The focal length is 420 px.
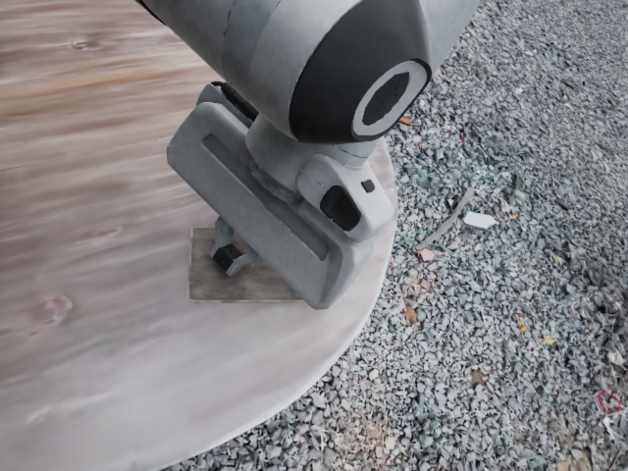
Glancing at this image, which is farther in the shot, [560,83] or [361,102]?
[560,83]

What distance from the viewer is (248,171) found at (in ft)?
1.123

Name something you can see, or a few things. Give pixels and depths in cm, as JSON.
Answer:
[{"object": "long thin strip", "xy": [469, 193], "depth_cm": 122.6}, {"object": "white block", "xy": [468, 221], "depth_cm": 118.0}]

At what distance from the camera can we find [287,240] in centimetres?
34.0

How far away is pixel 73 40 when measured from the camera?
1.613 ft

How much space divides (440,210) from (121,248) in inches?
38.08

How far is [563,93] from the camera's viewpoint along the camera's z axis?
5.383 ft

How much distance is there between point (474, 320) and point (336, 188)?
34.64 inches

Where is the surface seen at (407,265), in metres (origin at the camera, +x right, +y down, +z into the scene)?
(0.242, 0.077, 1.083)

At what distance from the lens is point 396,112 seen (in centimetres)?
23.8

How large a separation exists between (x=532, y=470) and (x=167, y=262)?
36.89 inches

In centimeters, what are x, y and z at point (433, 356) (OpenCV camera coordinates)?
(27.7, 28.1, 97.4)

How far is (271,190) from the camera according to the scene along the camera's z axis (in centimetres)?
32.0

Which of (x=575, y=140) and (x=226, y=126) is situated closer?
(x=226, y=126)

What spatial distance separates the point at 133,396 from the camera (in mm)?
337

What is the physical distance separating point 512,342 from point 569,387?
0.170 m

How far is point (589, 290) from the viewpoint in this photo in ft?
3.854
